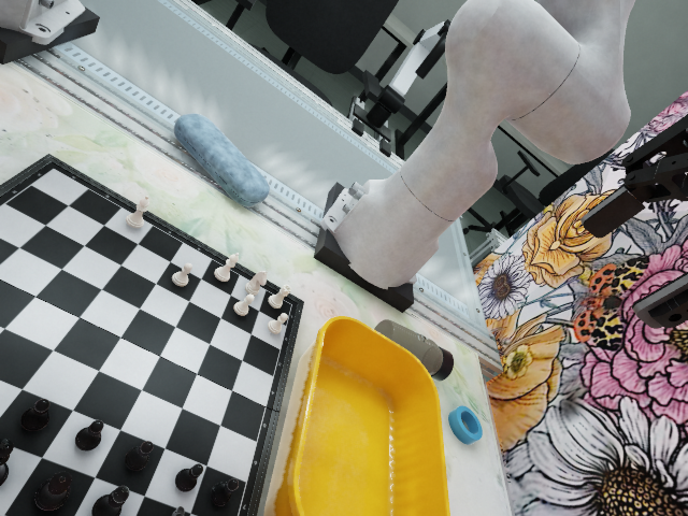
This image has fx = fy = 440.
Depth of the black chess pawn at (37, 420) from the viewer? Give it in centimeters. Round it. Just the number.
29

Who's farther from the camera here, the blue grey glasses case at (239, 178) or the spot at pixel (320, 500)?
blue grey glasses case at (239, 178)

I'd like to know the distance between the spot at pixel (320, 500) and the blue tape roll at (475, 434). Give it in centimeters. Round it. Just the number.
27

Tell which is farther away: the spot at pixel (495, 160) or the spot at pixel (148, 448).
spot at pixel (495, 160)

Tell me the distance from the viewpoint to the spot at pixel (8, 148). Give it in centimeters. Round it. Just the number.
45

